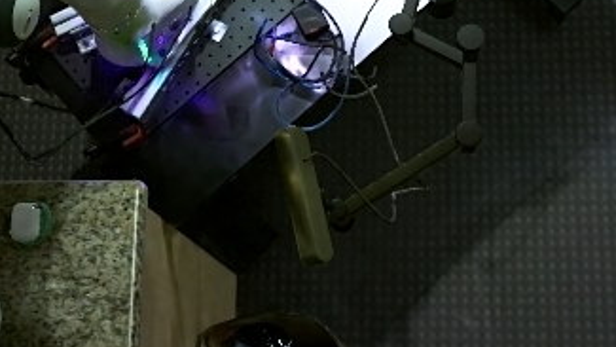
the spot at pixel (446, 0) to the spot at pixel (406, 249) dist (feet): 2.7
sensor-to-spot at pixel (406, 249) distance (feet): 8.6
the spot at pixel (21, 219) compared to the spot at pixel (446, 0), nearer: spot at pixel (21, 219)
